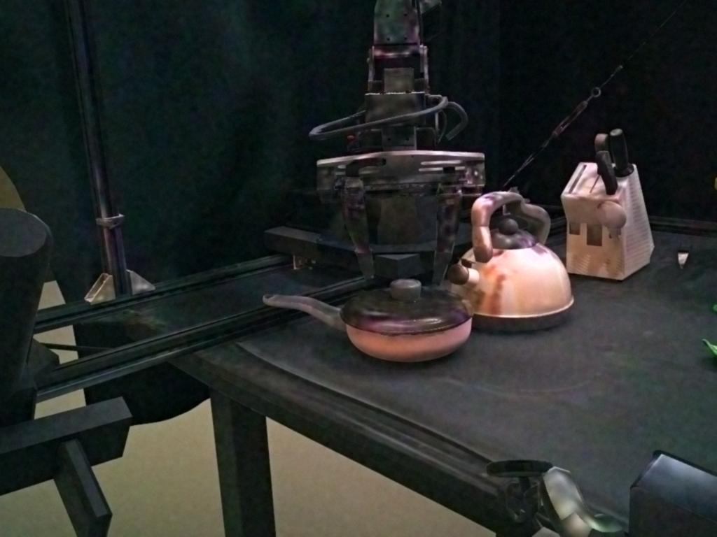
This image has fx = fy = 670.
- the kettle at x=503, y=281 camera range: 63.0 cm.
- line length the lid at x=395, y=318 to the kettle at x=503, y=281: 13.1 cm.
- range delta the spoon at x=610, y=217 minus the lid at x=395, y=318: 16.4 cm.
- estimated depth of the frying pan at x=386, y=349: 56.0 cm.
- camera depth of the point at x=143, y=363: 59.4 cm.
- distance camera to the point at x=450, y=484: 41.4 cm.
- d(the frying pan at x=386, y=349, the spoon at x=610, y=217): 32.0 cm.
